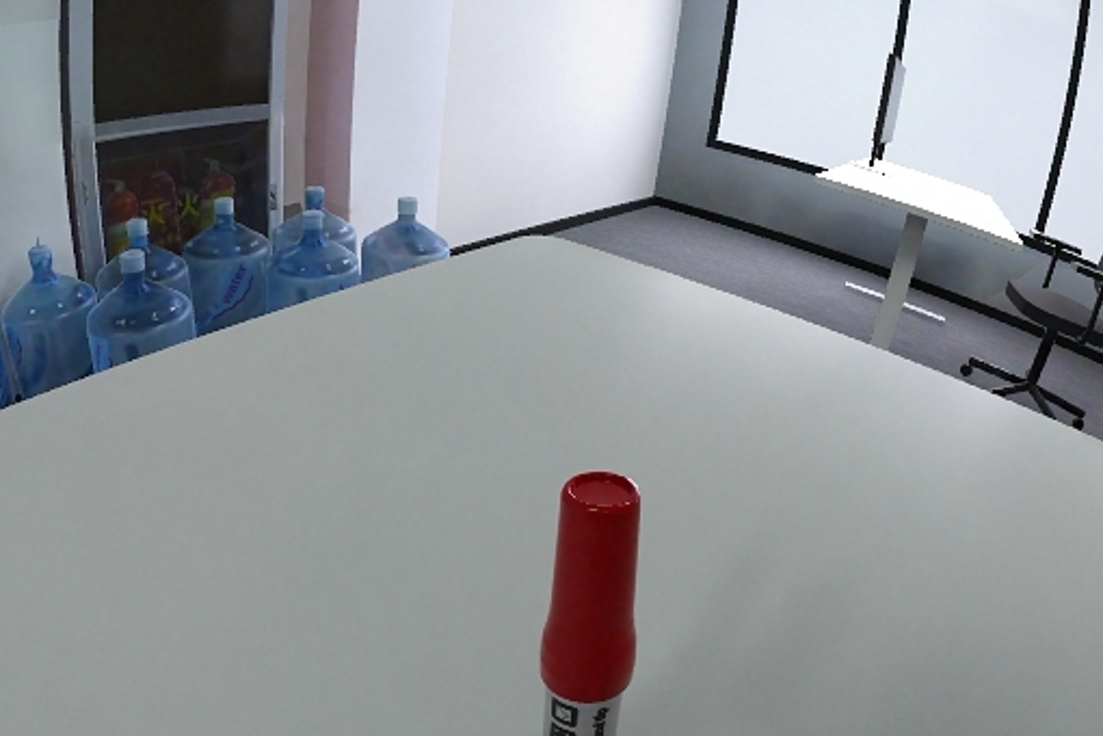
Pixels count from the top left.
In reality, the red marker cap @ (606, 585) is 1.1 centimeters wide.
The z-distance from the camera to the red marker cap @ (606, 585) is 7.6 centimeters.
